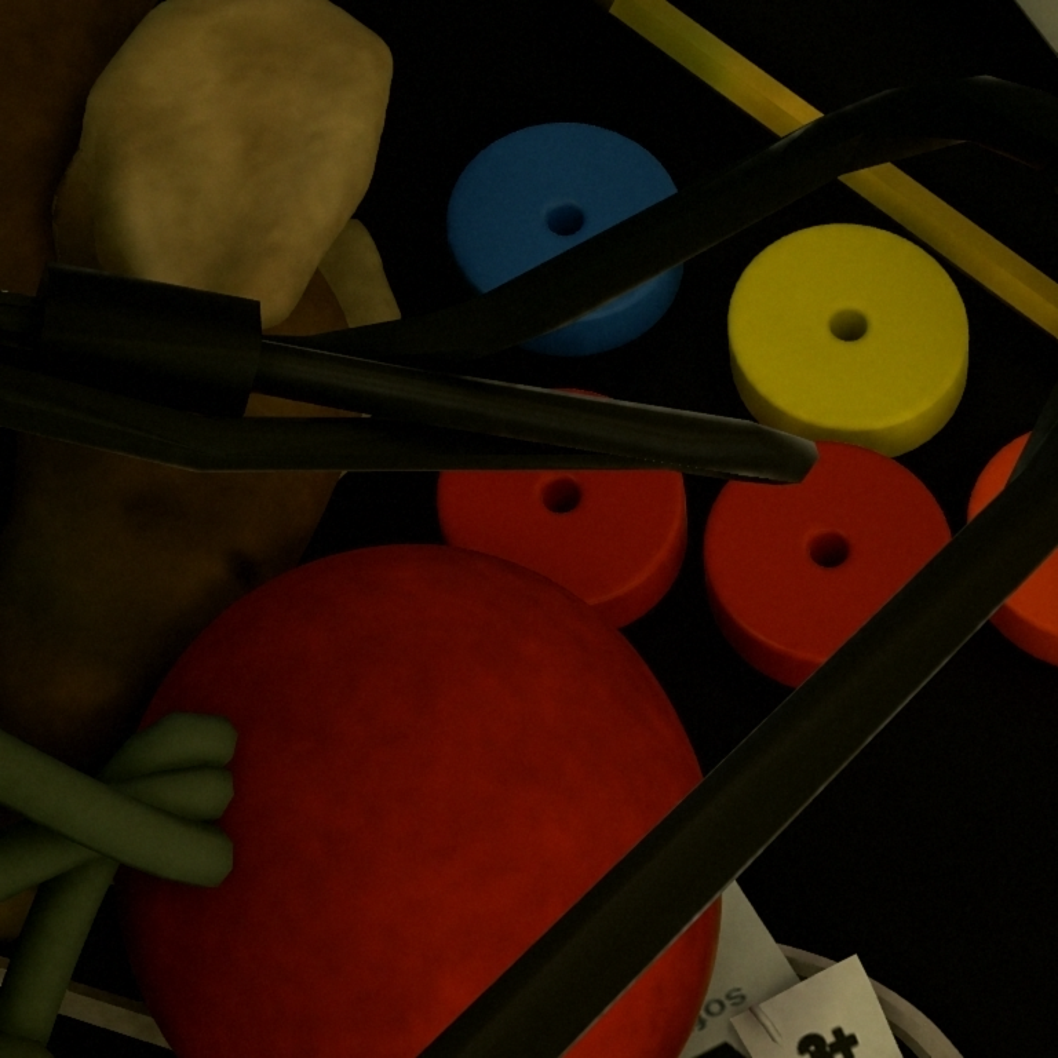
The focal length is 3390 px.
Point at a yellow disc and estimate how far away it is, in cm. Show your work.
Pixel: (865, 345)
Endpoints: (728, 310), (968, 360)
Apparent size = sqrt((968 - 728)^2 + (360 - 310)^2) = 245 px
Physical size ≈ 3.6 cm
Depth = focal length * physical size / apparent size = 3390 * 3.6 / 245 = 49.8 cm
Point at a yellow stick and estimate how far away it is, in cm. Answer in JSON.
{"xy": [1028, 287], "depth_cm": 50.4}
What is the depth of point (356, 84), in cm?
45.9
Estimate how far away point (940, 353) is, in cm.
49.7
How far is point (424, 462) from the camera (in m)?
0.296
